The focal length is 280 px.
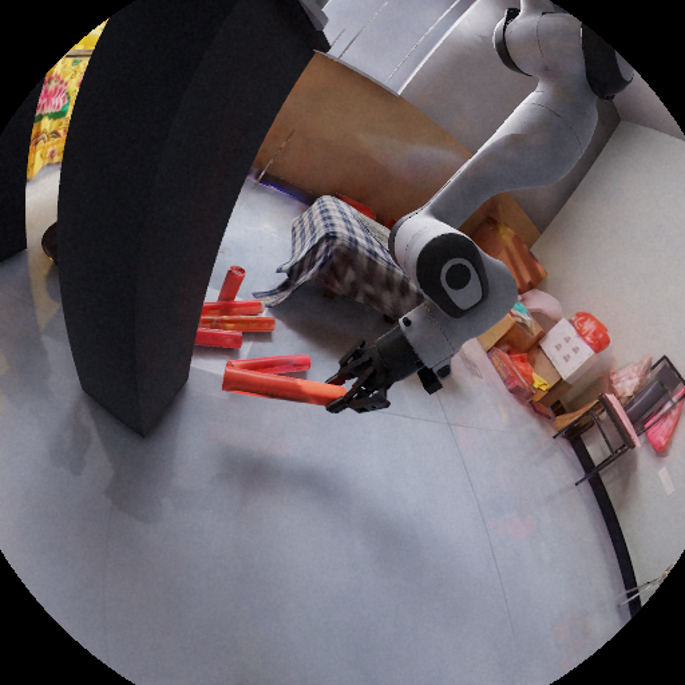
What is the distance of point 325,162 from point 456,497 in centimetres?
193.5

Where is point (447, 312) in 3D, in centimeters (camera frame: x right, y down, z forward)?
(13.3, -3.8, 33.1)

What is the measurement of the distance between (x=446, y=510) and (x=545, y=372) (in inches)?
56.98

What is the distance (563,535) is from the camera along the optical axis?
2.155ft

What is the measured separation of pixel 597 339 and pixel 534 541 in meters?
1.316

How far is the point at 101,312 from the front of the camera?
7.68 inches

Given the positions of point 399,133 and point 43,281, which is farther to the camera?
point 399,133

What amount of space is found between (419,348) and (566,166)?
325 millimetres

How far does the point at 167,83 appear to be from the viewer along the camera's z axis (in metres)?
0.088

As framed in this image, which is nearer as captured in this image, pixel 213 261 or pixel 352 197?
pixel 213 261

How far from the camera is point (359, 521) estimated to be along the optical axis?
1.375 ft

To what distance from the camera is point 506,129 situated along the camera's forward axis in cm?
23.1

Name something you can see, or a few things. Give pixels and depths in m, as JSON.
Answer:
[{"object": "red bag", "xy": [597, 335], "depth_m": 1.199}, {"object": "short red candle", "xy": [234, 337], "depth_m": 0.533}, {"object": "white box", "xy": [562, 340], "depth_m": 1.392}]

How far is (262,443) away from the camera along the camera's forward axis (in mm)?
441

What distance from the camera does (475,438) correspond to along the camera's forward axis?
2.655ft

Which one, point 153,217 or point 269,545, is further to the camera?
point 269,545

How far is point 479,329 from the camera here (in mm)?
348

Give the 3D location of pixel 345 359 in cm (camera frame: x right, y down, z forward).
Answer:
(0.6, 2.8, 46.9)
